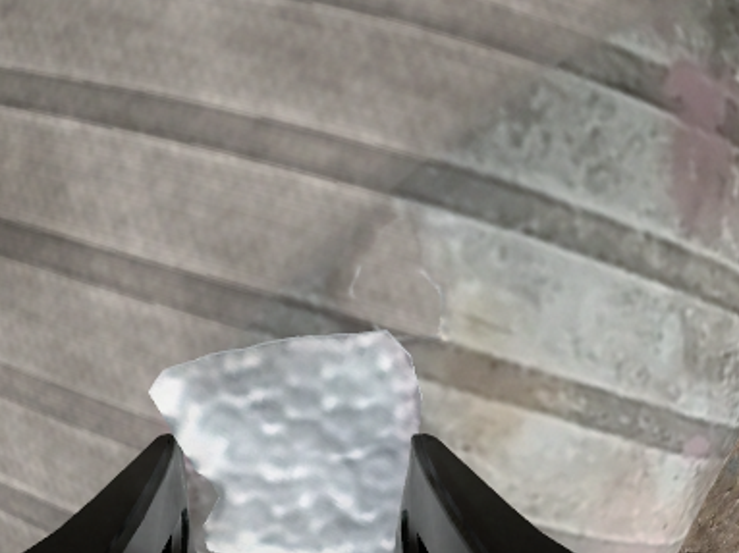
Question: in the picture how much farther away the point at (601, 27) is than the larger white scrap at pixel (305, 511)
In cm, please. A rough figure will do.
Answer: 5 centimetres

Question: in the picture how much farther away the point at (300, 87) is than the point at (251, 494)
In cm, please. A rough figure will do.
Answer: 6 centimetres

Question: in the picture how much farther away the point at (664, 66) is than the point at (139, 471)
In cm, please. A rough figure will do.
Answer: 7 centimetres

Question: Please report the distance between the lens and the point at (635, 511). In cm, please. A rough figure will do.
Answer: 17 centimetres

